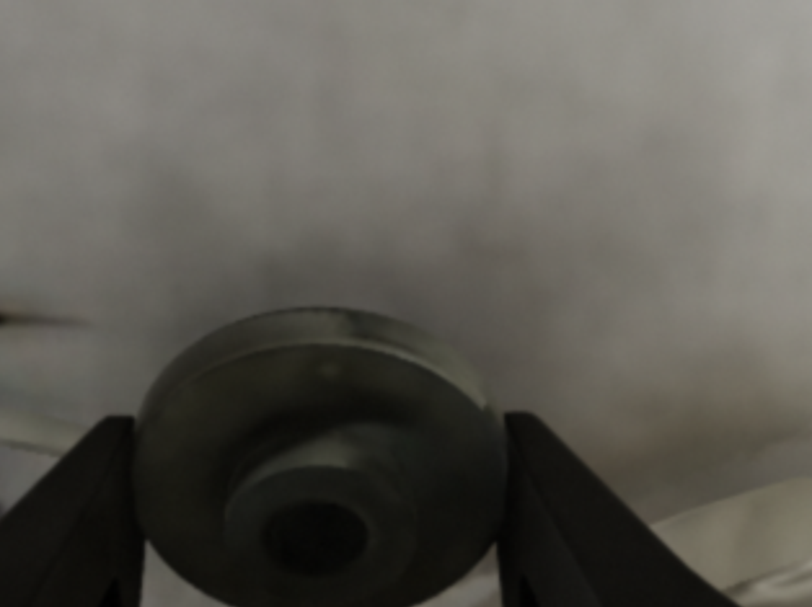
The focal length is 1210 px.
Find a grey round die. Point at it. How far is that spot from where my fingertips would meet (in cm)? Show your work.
Where the fingertips would meet: at (319, 462), depth: about 11.7 cm
Grey round die: at (345, 515), depth: about 11.4 cm
Forward = object depth - fingertip depth = 11.4 - 11.7 = -0.3 cm
Right of the fingertips: about 0.2 cm
Down from the fingertips: about 0.4 cm
Total distance = sqrt(forward^2 + right^2 + down^2) = sqrt((-0.3)^2 + 0.2^2 + 0.4^2) = 0.5 cm
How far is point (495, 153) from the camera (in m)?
0.123
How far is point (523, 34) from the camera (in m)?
0.116
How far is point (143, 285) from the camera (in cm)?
13.2
